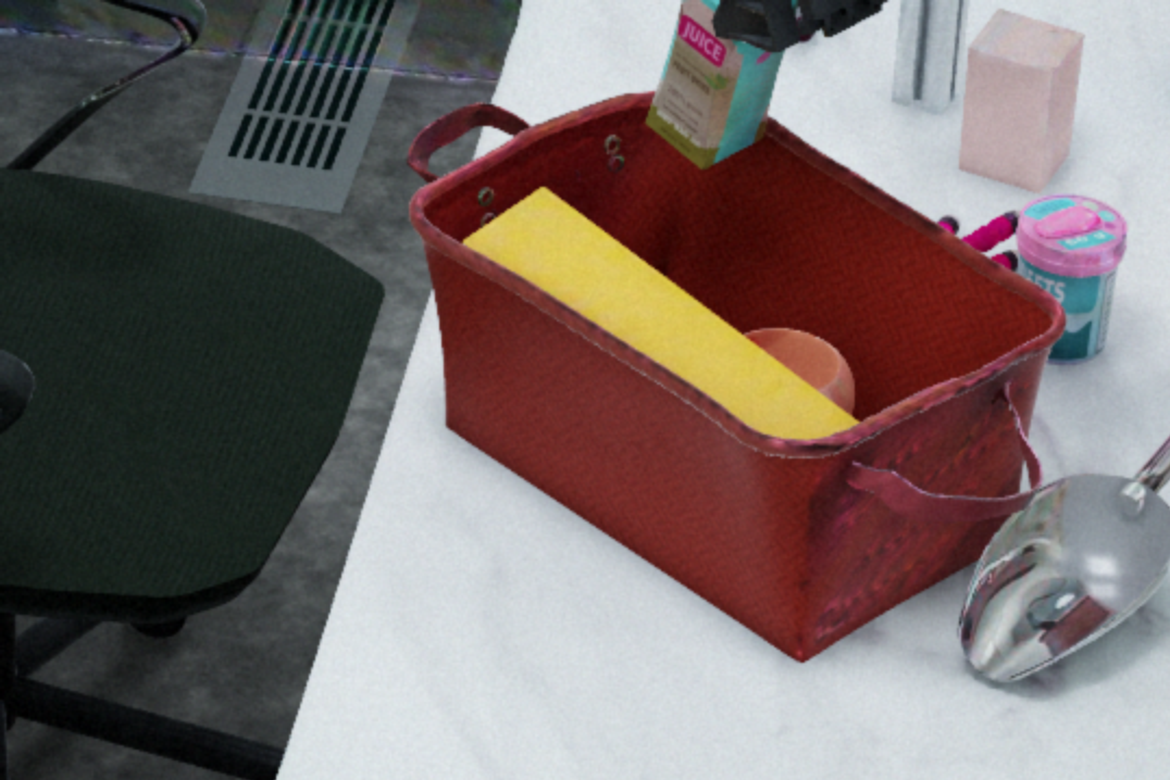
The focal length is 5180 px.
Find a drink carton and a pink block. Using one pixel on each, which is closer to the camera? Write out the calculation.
Drink carton: at (703, 122), depth ≈ 322.8 cm
Pink block: at (1001, 140), depth ≈ 356.4 cm
Compare the depths: 322.8 < 356.4
Closer: drink carton
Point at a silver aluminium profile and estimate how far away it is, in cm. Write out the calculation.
Location: (936, 24)
Edge pixels: (896, 52), (962, 58)
Apparent size = √((962 − 896)² + (58 − 52)²) = 66 px
Real size ≈ 4.9 cm
Distance = focal length × real size ÷ apparent size = 5180 × 4.9 ÷ 66 = 384.6 cm
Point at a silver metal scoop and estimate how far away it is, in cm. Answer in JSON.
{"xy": [1101, 542], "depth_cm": 322.1}
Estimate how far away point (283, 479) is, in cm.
374.4
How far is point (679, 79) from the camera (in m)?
3.226
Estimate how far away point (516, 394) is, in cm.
322.1
